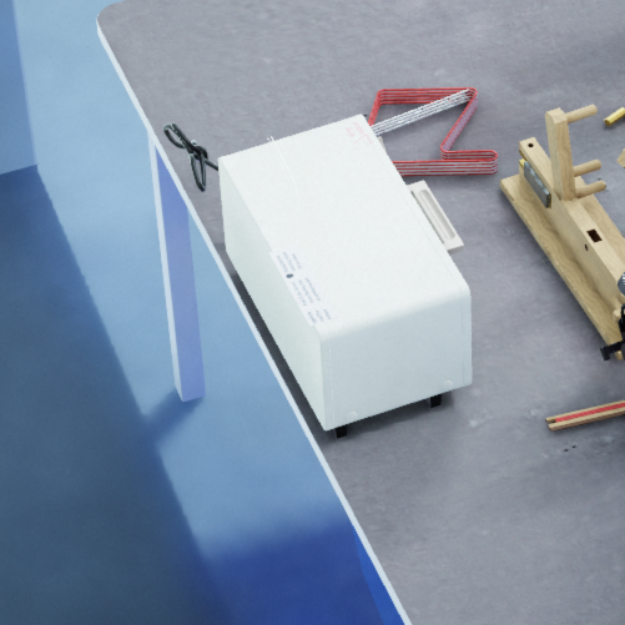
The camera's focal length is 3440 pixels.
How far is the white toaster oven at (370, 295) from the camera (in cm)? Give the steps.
Real size ~ 39.8 cm
Endpoints: (284, 138), (432, 407)
Apparent size = sqrt((432 - 284)**2 + (407 - 138)**2) = 307 px
Depth = focal length * real size / apparent size = 3440 * 39.8 / 307 = 446.0 cm
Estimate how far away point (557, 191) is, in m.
4.500
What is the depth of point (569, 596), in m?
4.133
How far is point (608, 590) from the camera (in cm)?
413.5
